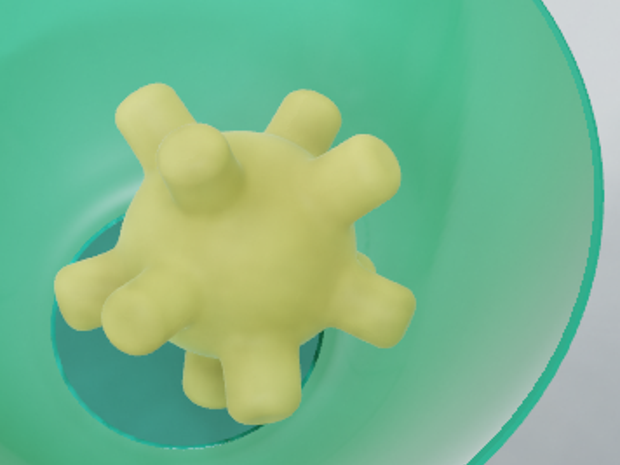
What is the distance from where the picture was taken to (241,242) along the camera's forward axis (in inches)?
8.04

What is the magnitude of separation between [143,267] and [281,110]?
0.160ft

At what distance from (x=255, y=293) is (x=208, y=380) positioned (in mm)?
37

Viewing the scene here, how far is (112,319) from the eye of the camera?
19.7 centimetres

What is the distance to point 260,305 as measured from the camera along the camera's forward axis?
0.207m

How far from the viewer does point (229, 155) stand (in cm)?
19.8

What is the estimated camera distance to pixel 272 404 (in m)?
0.206

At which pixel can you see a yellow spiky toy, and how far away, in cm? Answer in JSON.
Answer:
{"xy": [239, 258], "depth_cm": 20.4}

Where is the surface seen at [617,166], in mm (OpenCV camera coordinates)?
(81, -17, 284)

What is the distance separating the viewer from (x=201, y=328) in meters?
0.210

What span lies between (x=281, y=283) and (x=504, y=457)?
0.253 ft

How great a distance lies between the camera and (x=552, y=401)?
254mm

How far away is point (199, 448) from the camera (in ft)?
0.795

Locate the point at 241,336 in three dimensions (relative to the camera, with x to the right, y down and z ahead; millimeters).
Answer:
(-13, 20, 211)

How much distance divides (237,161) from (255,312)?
2.9 cm
